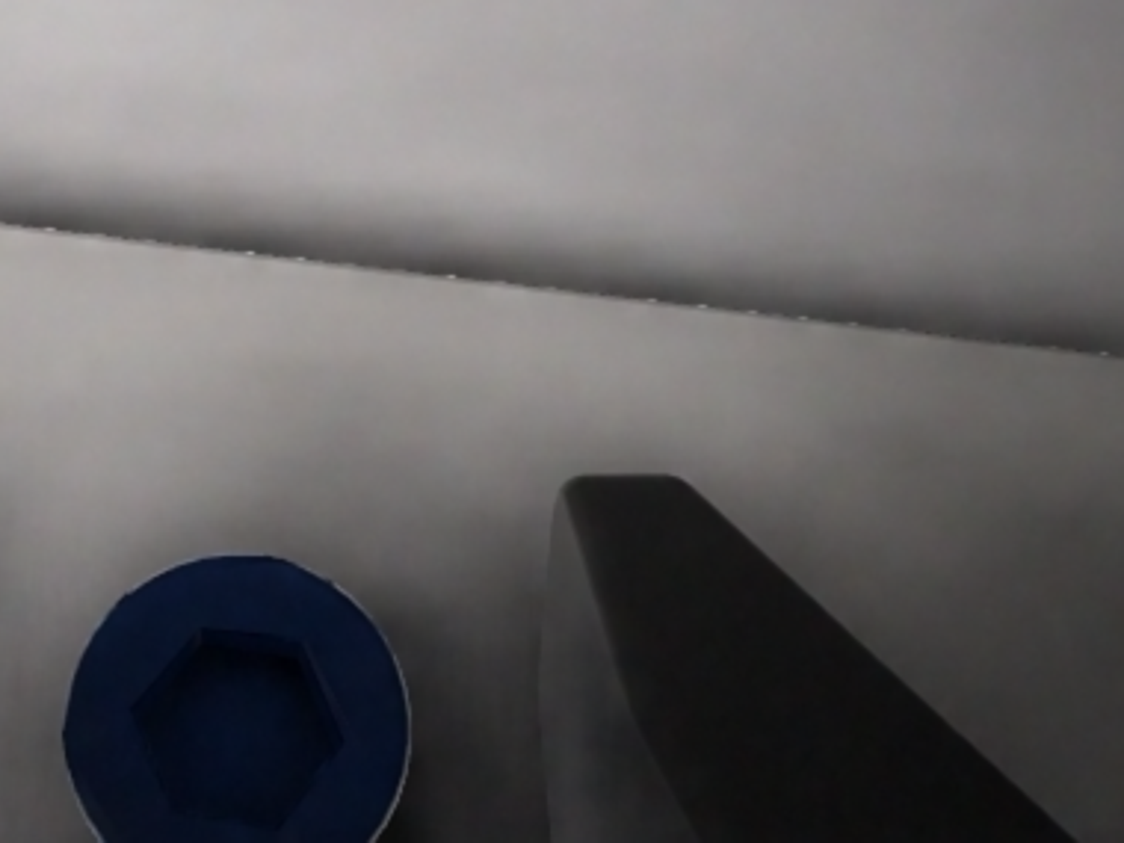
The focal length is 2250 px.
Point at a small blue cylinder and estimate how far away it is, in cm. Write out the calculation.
Location: (181, 711)
Edge pixels: (65, 698), (408, 698)
Size in the image = 408 - 65 = 343 px
True size ≈ 1.2 cm
Distance = focal length × true size / size in the image = 2250 × 1.2 / 343 = 7.9 cm
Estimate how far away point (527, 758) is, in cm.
9.5
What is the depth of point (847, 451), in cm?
9.9
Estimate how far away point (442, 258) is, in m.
0.12
